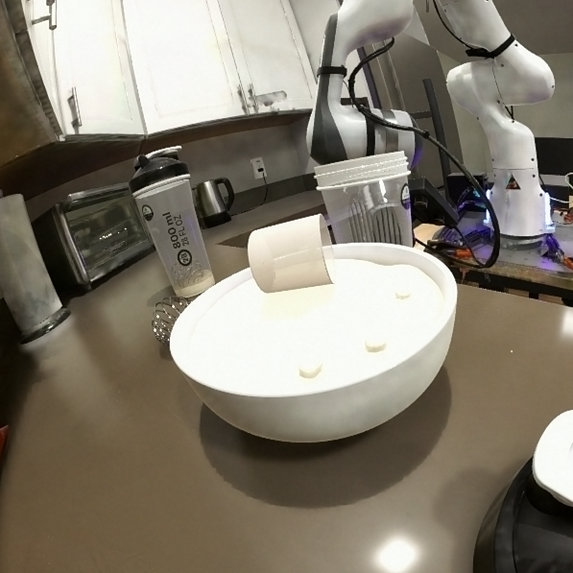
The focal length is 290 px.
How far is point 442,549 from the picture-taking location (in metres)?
0.067

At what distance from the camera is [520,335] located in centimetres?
15.9

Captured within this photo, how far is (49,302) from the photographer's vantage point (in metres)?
0.471

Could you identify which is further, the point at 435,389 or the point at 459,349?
the point at 459,349

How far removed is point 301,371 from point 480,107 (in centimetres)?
63.8

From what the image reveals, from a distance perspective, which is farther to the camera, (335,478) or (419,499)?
(335,478)

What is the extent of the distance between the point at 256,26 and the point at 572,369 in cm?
161.9

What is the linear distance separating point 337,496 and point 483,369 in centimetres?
11.9

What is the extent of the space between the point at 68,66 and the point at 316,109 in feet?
2.583

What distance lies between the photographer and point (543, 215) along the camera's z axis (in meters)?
0.421

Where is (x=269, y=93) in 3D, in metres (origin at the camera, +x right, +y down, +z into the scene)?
(-0.080, -0.891, 1.115)

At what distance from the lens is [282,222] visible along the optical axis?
35.33 inches

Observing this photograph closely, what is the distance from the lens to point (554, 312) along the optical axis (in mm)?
161

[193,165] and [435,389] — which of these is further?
[193,165]

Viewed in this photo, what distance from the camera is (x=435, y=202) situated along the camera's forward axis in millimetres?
358

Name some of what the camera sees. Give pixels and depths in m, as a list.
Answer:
- cabinet door (184, 82): 0.896 m
- clear open shaker cup (355, 197): 0.223 m
- paper towel roll (7, 242): 0.378 m
- white scoop (301, 248): 0.165 m
- closed shaker bottle (164, 208): 0.359 m
- white bowl (383, 393): 0.092 m

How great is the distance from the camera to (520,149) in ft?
1.278

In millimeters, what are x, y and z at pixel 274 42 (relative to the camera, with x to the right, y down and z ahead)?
(-62, -1209, 1058)
